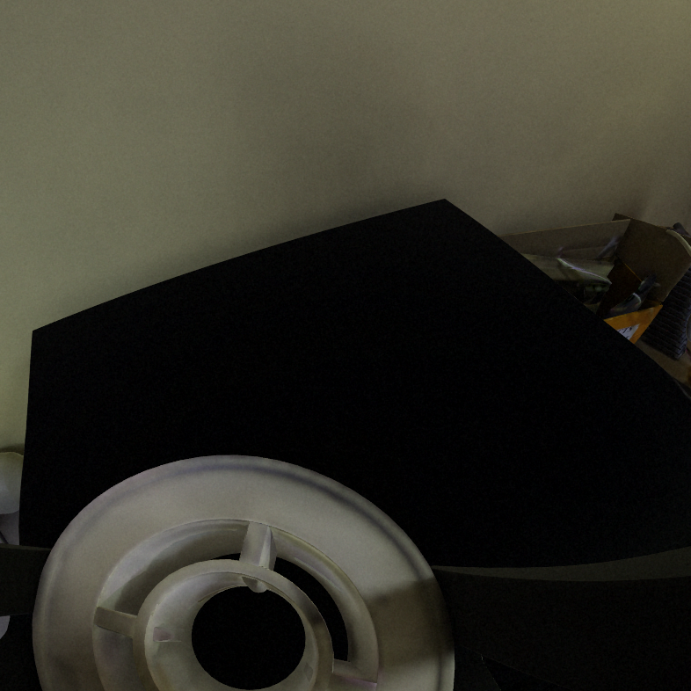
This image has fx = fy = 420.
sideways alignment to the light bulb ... Left by 199 millimetres.
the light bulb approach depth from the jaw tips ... 183 millimetres.
